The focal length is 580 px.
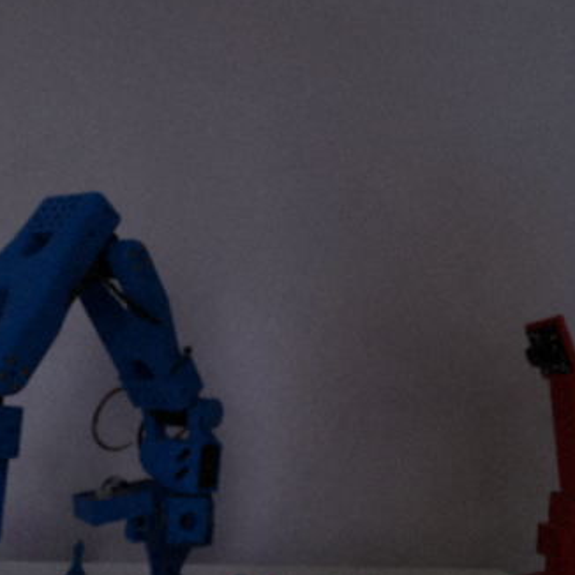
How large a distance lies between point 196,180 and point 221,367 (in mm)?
198

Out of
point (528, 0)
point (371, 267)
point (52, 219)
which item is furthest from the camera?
point (528, 0)

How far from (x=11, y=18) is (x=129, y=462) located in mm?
449

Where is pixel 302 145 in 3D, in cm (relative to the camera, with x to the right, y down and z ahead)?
(2.2, -15.1, 68.2)

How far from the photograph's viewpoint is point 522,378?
0.67m

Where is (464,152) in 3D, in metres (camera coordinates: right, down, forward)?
(0.216, -0.158, 0.712)

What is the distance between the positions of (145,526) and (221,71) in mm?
476

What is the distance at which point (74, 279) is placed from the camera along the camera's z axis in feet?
1.20

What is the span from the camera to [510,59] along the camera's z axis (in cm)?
74.7

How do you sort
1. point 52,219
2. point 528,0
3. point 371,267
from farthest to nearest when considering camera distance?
point 528,0
point 371,267
point 52,219

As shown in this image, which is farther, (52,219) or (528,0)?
(528,0)

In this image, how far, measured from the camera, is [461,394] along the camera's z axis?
65.0cm

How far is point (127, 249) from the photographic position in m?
0.40

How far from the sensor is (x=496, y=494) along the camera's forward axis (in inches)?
24.85

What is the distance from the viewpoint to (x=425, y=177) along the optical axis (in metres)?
0.70

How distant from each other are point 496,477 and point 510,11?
0.57 metres

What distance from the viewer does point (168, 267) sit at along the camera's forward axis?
0.63m

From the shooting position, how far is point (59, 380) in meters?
0.59

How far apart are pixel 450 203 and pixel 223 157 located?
0.26 m

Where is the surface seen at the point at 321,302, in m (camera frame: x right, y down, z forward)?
(0.041, 0.020, 0.649)

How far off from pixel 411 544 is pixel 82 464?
1.173ft

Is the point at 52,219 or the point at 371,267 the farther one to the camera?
the point at 371,267
